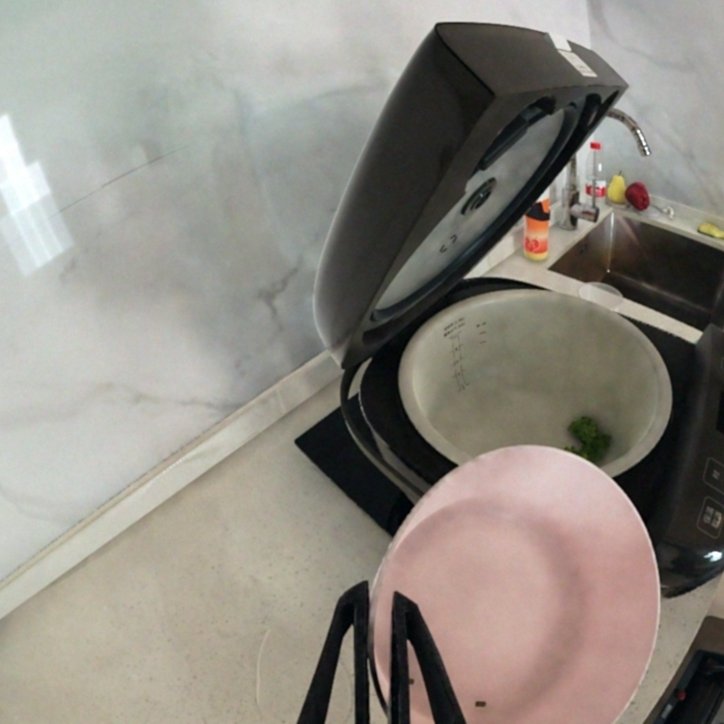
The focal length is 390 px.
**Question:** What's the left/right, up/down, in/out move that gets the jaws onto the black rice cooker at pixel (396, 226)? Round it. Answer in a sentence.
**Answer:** The black rice cooker at pixel (396, 226) is 1cm to the right, 11cm up and 7cm forward.

